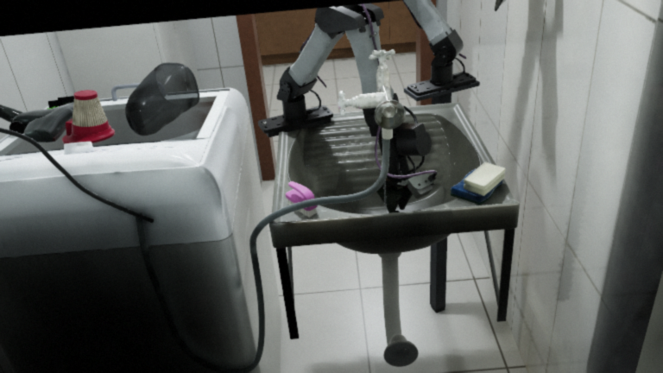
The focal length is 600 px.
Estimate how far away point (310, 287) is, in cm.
239.9
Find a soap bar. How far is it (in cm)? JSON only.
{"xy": [478, 180], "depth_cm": 125.5}
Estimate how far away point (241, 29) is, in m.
2.728
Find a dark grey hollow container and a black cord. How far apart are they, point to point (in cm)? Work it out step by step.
Dark grey hollow container: pixel (146, 107), depth ≈ 135.6 cm
Black cord: pixel (94, 194), depth ≈ 118.7 cm
Offset across the image ≈ 20.1 cm
Depth offset = 135.6 - 118.7 = 16.9 cm
Straight-line distance = sqrt(offset across the image^2 + depth offset^2) = sqrt(20.1^2 + 16.9^2) = 26.3 cm
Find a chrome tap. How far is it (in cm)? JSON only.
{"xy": [386, 105], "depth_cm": 110.6}
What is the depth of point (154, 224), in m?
1.253
